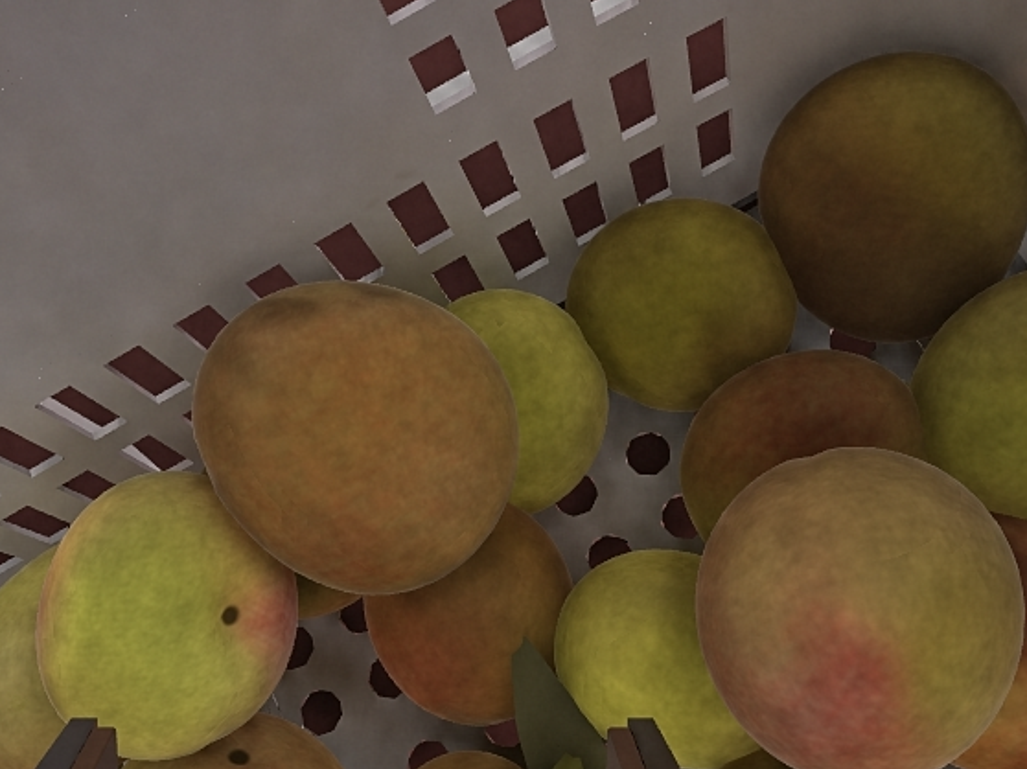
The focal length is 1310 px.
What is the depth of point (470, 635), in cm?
27.1
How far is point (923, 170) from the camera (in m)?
0.267
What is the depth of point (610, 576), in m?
0.272
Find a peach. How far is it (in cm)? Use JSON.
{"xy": [928, 148], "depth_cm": 26.7}
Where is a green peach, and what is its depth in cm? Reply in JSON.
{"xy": [140, 628], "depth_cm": 24.2}
